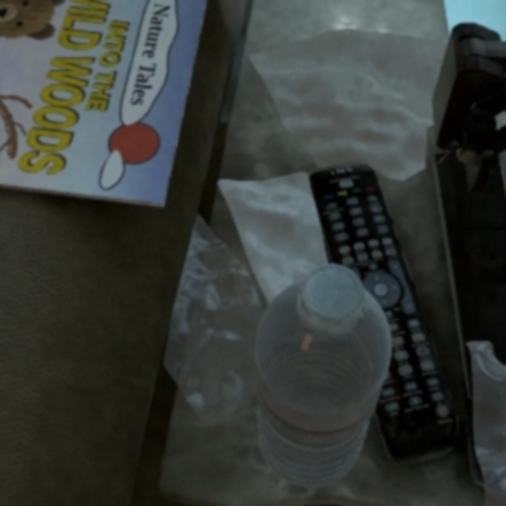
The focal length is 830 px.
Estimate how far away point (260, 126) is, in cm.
62.7
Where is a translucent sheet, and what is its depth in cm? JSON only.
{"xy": [375, 102], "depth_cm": 61.8}
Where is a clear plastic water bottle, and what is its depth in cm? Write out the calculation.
Position in the image: (340, 389)
Endpoints: (255, 375), (379, 394)
Size in pixels = sqrt((379 - 255)**2 + (394 - 375)**2) = 125 px
Actual size ~ 5.8 cm
Distance = focal length * actual size / size in pixels = 830 * 5.8 / 125 = 38.5 cm
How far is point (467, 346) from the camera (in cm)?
51.5
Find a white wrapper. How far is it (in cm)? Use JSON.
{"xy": [276, 238], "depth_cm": 55.0}
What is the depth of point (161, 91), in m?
0.45
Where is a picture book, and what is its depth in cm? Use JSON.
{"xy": [107, 38], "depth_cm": 45.9}
